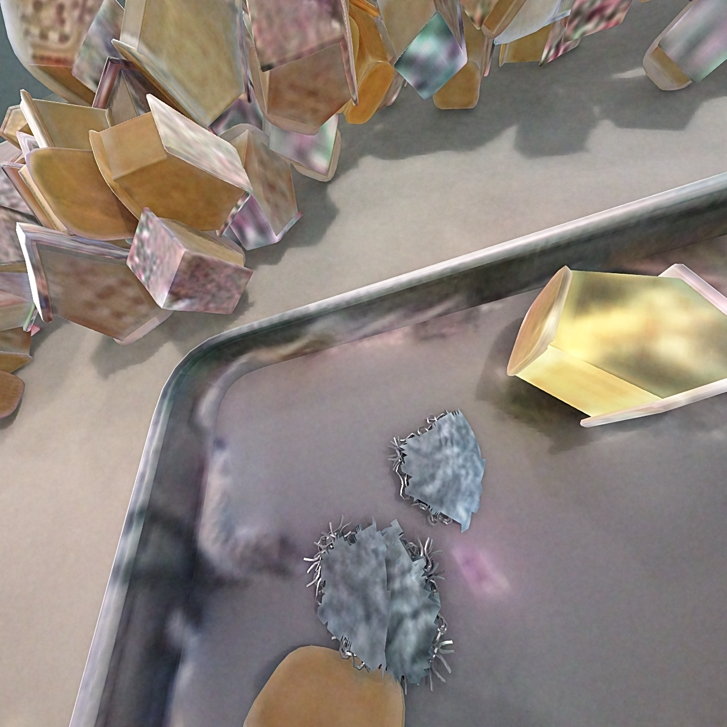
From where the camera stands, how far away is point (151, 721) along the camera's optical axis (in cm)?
10.7

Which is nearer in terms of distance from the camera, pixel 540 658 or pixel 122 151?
pixel 540 658

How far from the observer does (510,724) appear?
3.62 inches

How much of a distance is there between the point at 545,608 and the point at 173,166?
30.2 cm

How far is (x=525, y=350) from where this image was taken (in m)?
0.120

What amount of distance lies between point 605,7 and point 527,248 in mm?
268

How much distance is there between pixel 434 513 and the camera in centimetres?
11.6

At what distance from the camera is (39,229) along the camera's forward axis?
0.499 ft

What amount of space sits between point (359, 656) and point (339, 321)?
16.0 centimetres

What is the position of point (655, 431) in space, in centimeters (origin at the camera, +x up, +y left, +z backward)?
(-3.3, -14.4, -11.8)

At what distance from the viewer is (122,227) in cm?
16.8

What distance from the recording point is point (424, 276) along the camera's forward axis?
14.1cm

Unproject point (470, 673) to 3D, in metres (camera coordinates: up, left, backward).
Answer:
(-0.128, -0.044, -0.099)

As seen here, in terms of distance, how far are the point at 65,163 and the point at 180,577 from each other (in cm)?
25.0

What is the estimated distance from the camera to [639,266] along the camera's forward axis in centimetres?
15.1

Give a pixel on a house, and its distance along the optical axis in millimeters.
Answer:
[617,325], 100 millimeters

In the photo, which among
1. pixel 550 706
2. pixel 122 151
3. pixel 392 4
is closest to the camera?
pixel 550 706

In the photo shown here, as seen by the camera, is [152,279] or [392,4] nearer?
[152,279]
